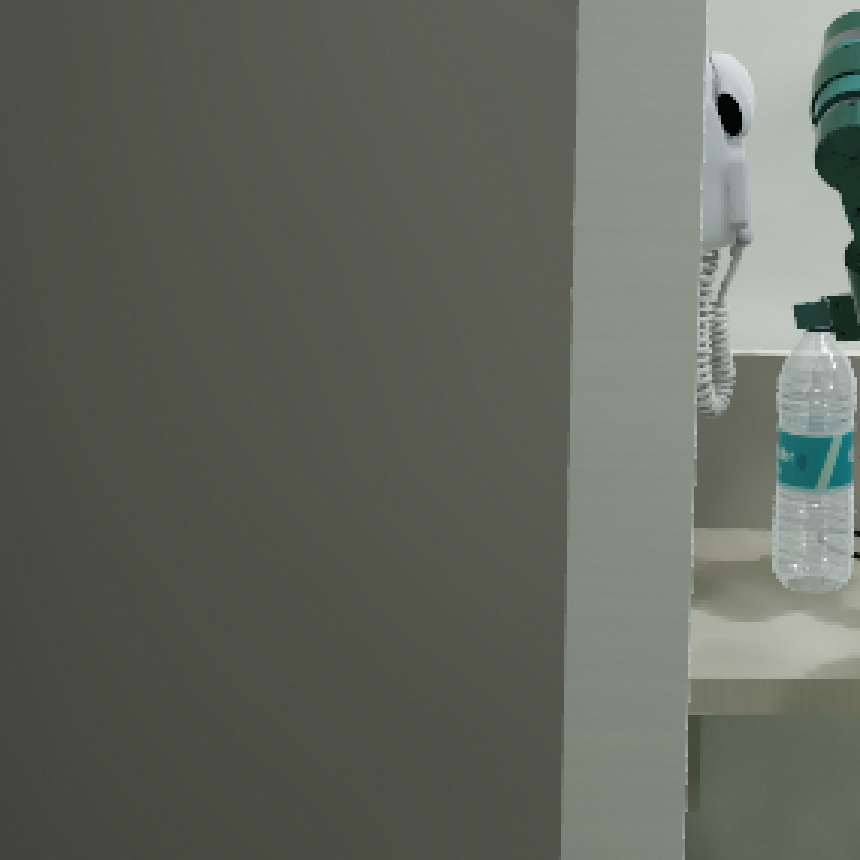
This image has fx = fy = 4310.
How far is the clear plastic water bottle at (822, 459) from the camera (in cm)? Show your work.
Real size: about 7.4 cm
Opposite edges: (776, 459), (853, 460)
Size in pixels = sqrt((853 - 776)^2 + (460 - 459)^2) = 77 px
Depth = focal length * real size / size in pixels = 4310 * 7.4 / 77 = 414.2 cm
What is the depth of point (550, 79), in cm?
317.9
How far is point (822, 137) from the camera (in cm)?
347.1
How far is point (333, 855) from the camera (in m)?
3.302
